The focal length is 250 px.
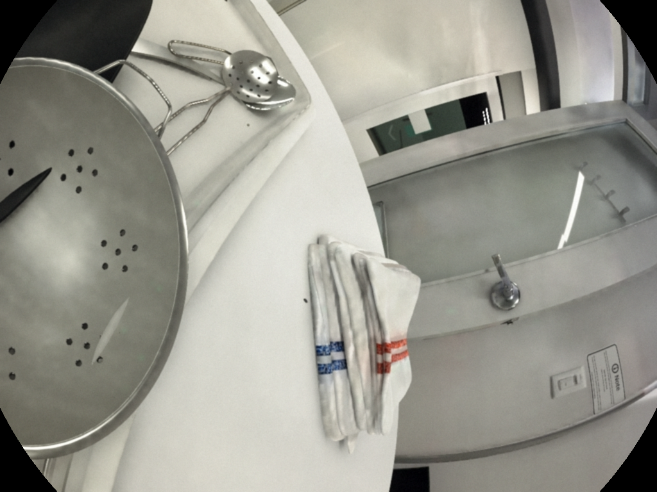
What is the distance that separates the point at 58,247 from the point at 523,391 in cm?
90.4

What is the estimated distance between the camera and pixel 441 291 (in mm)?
703

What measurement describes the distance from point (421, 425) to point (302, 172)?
0.782m

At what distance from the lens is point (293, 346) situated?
16.2 centimetres

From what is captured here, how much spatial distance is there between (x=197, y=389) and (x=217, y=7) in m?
0.300

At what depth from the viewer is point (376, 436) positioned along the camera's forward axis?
0.774 ft

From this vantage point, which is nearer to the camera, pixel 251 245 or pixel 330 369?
pixel 251 245

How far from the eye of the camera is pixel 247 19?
0.181 meters

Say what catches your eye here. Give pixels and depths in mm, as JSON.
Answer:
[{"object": "folded towel", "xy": [376, 332], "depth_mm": 174}, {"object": "metal utensil", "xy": [193, 57], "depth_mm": 113}, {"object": "steel utensil", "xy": [151, 49], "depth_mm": 87}, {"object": "wire-handled utensil", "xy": [235, 86], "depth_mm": 156}]

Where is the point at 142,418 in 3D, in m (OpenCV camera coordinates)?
(-0.074, 0.068, 0.064)

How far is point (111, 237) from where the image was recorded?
6.3cm

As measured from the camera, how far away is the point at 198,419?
0.281 feet

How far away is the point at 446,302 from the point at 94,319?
0.767m

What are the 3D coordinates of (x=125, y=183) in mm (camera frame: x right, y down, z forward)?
(-67, -21, 63)

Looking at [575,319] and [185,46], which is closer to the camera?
[185,46]

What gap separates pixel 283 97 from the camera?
18.2 cm

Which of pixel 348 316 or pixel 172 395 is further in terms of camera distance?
pixel 348 316

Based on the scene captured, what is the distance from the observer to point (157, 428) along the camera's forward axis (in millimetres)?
67
